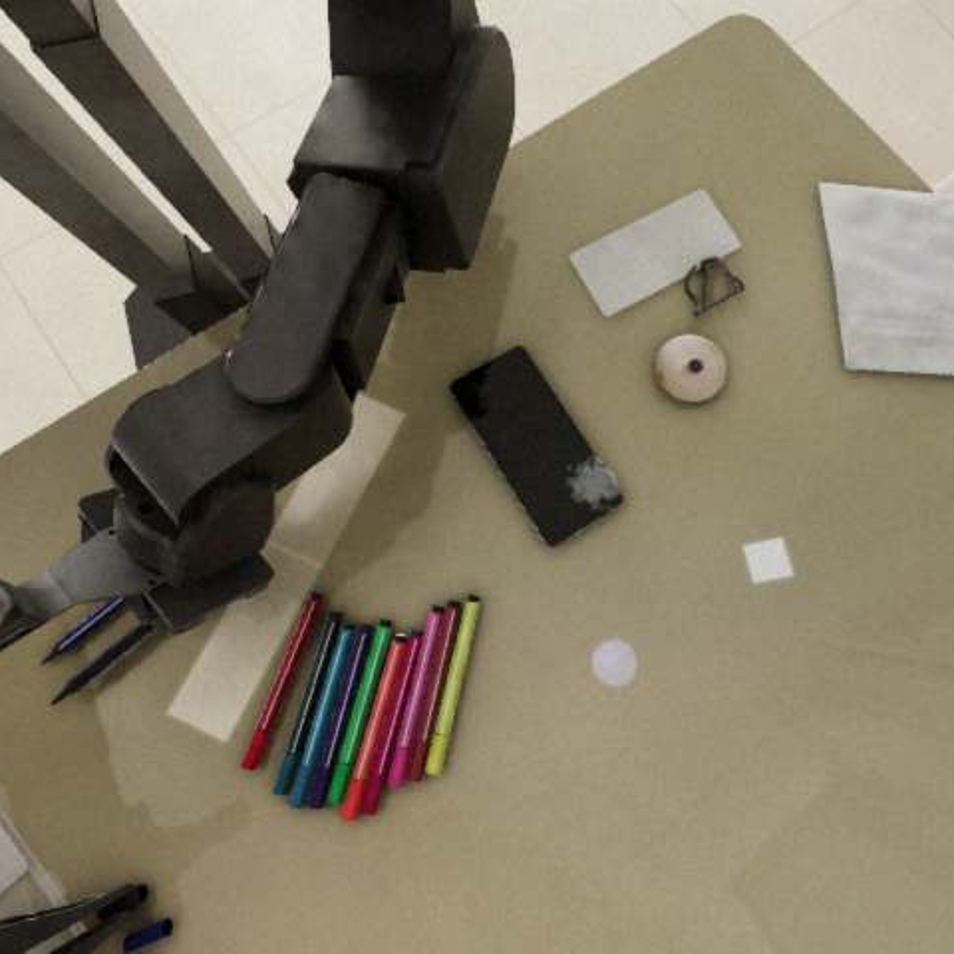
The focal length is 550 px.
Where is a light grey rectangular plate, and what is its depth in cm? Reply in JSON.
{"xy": [638, 259], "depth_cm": 50.3}
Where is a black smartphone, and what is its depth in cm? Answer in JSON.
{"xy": [495, 400], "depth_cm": 46.1}
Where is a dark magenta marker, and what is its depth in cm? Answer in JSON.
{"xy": [398, 708], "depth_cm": 40.5}
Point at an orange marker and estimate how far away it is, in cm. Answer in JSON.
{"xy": [392, 658], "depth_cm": 41.2}
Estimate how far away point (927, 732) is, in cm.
43.0
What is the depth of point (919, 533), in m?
0.464
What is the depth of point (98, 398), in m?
0.454
